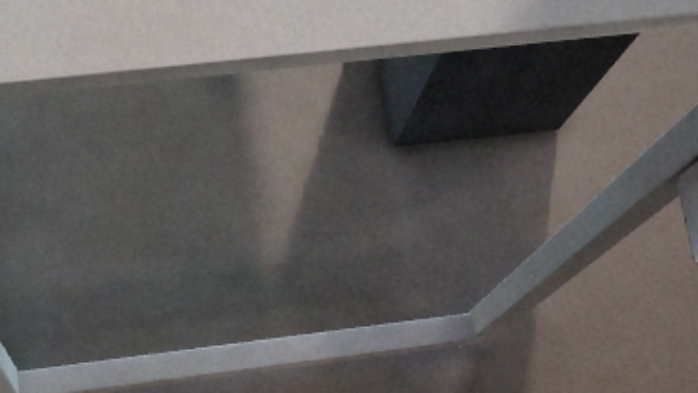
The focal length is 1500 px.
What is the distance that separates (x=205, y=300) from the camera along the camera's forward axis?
1.168 meters

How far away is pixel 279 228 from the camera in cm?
119.0

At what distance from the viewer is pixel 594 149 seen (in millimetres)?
1240

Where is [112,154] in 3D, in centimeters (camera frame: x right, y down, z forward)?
(-18.8, -3.3, 118.9)

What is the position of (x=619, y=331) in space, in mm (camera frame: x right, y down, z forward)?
(215, 107, 1202)

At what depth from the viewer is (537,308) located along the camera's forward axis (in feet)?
3.934

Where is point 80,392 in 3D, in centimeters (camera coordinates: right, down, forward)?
(-19.3, 14.0, 108.1)

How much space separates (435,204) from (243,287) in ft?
0.555

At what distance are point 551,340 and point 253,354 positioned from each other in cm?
24.7

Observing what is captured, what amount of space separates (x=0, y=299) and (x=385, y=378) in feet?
0.992

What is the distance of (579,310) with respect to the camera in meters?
1.203

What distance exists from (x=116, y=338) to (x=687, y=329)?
1.487ft

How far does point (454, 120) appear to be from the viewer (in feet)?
3.830

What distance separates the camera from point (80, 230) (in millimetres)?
1170

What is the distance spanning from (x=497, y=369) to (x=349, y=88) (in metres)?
0.256

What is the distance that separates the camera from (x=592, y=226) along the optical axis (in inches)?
32.39

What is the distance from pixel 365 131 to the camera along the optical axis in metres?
1.220

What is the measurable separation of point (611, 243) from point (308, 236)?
0.391 meters
